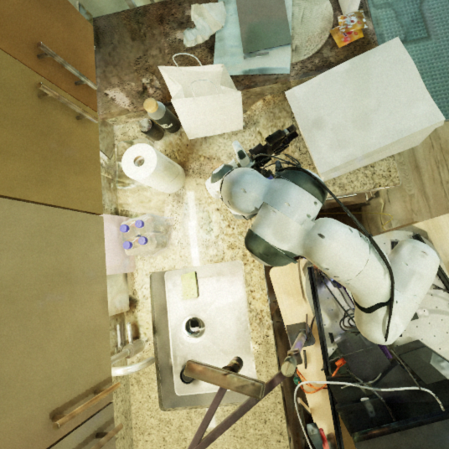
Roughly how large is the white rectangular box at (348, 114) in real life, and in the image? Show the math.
Physical size ~ 40.3 cm
Edge pixels: (304, 136), (422, 79)
Size in pixels = sqrt((422 - 304)**2 + (136 - 79)**2) = 131 px
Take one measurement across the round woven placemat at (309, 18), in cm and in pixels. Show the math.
Physical size ~ 16.4 cm
Edge pixels: (291, 20), (333, 16)
Size in pixels = sqrt((333 - 291)**2 + (20 - 16)**2) = 42 px
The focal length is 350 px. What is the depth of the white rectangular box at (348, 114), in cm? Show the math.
Depth = focal length * physical size / size in pixels = 350 * 40.3 / 131 = 107.7 cm
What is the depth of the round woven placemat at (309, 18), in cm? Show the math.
Depth = focal length * physical size / size in pixels = 350 * 16.4 / 42 = 136.7 cm
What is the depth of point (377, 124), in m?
1.098
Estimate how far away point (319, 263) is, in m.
0.661
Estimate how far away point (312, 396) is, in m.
1.139
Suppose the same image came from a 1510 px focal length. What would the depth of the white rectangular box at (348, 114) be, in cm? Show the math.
Depth = focal length * physical size / size in pixels = 1510 * 40.3 / 131 = 464.5 cm
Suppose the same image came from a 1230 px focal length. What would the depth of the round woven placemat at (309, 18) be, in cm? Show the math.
Depth = focal length * physical size / size in pixels = 1230 * 16.4 / 42 = 480.3 cm
